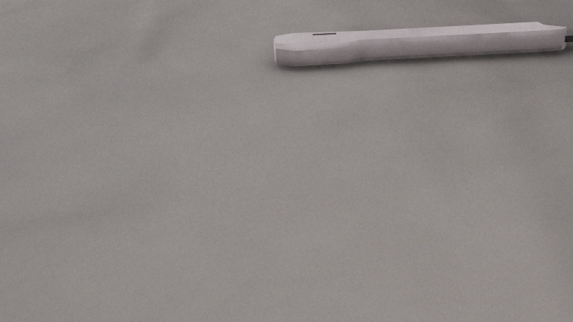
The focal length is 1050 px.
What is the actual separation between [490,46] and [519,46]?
1.3cm

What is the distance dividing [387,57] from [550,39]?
7.4cm

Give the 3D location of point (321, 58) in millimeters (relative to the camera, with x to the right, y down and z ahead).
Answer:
(16, -46, 474)

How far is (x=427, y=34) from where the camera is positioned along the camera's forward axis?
478mm

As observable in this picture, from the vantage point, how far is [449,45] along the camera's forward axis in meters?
0.474

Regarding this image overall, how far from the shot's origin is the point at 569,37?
47.6 centimetres

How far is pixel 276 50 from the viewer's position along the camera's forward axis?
18.76 inches

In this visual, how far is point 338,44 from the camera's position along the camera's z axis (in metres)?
0.473

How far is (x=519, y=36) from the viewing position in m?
0.473

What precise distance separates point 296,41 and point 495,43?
0.295ft

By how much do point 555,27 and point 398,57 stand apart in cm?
7.3

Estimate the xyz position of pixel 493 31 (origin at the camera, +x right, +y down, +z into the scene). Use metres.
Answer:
(0.094, -0.059, 0.476)

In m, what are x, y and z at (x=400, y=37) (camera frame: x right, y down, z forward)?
(0.051, -0.056, 0.475)

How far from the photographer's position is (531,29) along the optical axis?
47.5cm

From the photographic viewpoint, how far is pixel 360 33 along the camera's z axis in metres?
0.484

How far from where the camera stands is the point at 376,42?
475 millimetres

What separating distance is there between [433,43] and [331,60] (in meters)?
0.047

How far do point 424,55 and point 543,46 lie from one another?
54 millimetres
